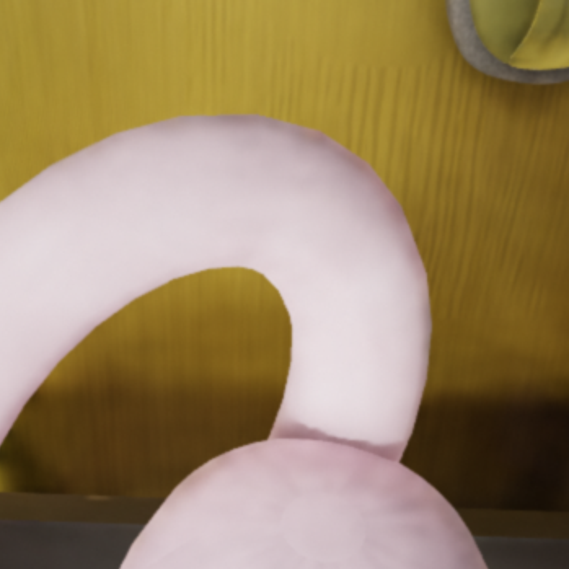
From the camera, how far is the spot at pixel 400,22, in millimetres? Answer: 445 millimetres
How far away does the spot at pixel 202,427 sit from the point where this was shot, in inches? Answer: 22.3 inches
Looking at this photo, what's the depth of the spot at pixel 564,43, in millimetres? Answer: 404 millimetres
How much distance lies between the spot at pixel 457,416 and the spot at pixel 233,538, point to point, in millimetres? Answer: 509 millimetres
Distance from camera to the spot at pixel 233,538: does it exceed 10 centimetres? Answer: nope
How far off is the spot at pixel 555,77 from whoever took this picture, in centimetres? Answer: 43.4 centimetres
